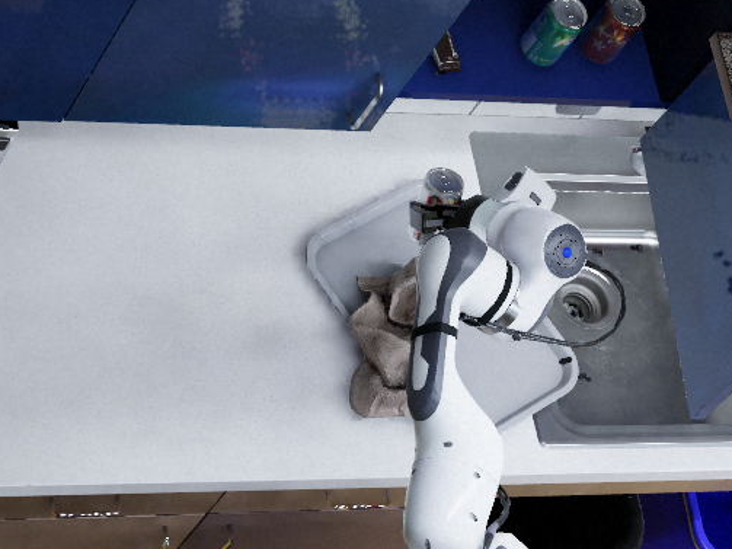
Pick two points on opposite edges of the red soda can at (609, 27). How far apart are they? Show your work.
Actual span ~ 5.8 cm
Endpoints: (595, 14), (627, 42)
Span in pixels = sqrt((627 - 595)**2 + (42 - 14)**2) = 43 px
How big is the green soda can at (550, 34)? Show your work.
Actual span ~ 11.2 cm
Endpoints: (528, 61), (579, 0)
Span in pixels = sqrt((579 - 528)**2 + (61 - 0)**2) = 80 px
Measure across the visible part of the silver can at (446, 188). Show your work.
Actual span ~ 5.7 cm
Endpoints: (422, 181), (462, 194)
Span in pixels = sqrt((462 - 422)**2 + (194 - 181)**2) = 42 px
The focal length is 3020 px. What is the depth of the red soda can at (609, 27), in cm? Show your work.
Depth = focal length * actual span / span in pixels = 3020 * 5.8 / 43 = 407.3 cm
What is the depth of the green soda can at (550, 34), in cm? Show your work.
Depth = focal length * actual span / span in pixels = 3020 * 11.2 / 80 = 422.8 cm
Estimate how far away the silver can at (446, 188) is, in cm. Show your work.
Depth = focal length * actual span / span in pixels = 3020 * 5.7 / 42 = 409.9 cm
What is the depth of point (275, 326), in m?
4.529
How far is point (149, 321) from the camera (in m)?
4.444
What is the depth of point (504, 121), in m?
4.900
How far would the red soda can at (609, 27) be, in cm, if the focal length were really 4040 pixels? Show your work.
Depth = focal length * actual span / span in pixels = 4040 * 5.8 / 43 = 544.9 cm
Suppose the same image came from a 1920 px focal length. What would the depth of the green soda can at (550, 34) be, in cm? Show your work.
Depth = focal length * actual span / span in pixels = 1920 * 11.2 / 80 = 268.8 cm
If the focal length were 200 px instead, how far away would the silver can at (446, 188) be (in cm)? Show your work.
Depth = focal length * actual span / span in pixels = 200 * 5.7 / 42 = 27.1 cm
